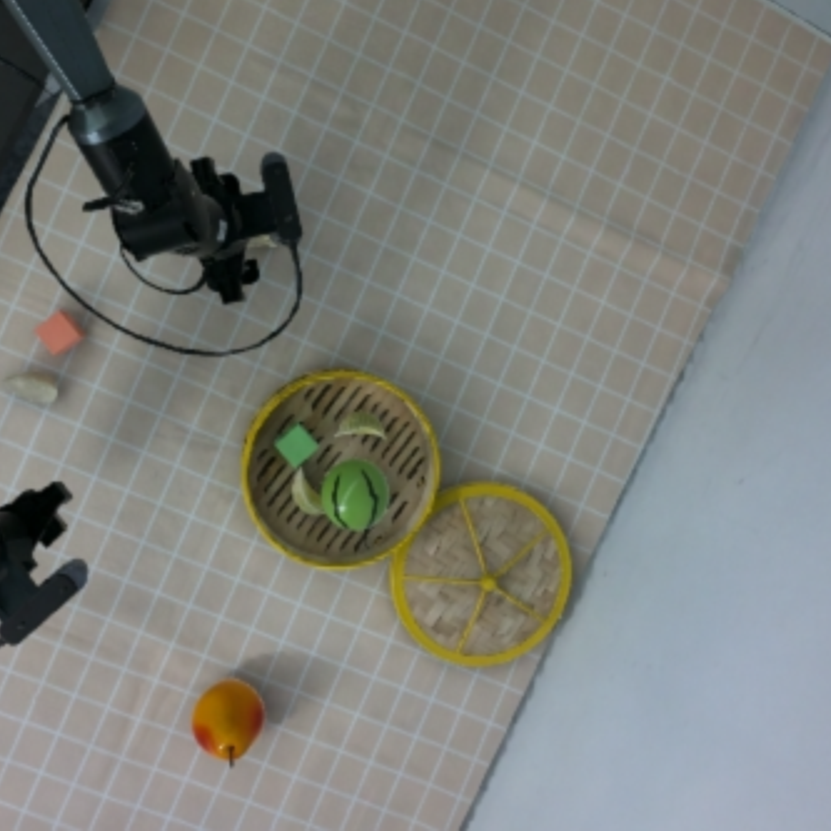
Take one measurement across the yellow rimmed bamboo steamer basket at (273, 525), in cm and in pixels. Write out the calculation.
Real size ≈ 22.3 cm
Edges: (340, 369), (340, 568)
Size in pixels = 568 − 369 = 199 px
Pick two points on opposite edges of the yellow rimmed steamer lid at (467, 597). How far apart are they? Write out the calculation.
Real size ≈ 21.7 cm
Edges: (429, 651), (537, 501)
Size in pixels = √((537 − 429)² + (651 − 501)²) = 185 px
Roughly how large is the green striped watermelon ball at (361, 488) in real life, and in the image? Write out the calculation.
Real size ≈ 7.1 cm
Edges: (331, 519), (379, 471)
Size in pixels = √((379 − 331)² + (519 − 471)²) = 68 px
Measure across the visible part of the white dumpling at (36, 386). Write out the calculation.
Real size ≈ 5.8 cm
Edges: (2, 380), (57, 390)
Size in pixels = √((57 − 2)² + (390 − 380)²) = 56 px
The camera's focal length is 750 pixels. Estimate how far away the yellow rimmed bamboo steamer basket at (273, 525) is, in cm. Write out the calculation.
Depth = focal length × real size ÷ size in pixels = 750 × 22.3 ÷ 199 = 84.0 cm
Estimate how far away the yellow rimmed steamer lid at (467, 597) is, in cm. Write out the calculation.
Depth = focal length × real size ÷ size in pixels = 750 × 21.7 ÷ 185 = 88.0 cm
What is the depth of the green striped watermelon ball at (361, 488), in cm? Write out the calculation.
Depth = focal length × real size ÷ size in pixels = 750 × 7.1 ÷ 68 = 78.3 cm
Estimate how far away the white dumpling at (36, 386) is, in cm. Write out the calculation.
Depth = focal length × real size ÷ size in pixels = 750 × 5.8 ÷ 56 = 77.7 cm
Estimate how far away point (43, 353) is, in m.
0.839
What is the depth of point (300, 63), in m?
0.864
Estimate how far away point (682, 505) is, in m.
0.815
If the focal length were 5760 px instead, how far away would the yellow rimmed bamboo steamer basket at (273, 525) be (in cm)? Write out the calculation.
Depth = focal length × real size ÷ size in pixels = 5760 × 22.3 ÷ 199 = 645.5 cm
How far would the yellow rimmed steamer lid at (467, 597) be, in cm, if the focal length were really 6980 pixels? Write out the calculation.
Depth = focal length × real size ÷ size in pixels = 6980 × 21.7 ÷ 185 = 818.7 cm
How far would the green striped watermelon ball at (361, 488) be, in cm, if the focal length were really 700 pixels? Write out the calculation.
Depth = focal length × real size ÷ size in pixels = 700 × 7.1 ÷ 68 = 73.1 cm
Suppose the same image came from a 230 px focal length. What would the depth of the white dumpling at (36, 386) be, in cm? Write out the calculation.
Depth = focal length × real size ÷ size in pixels = 230 × 5.8 ÷ 56 = 23.8 cm
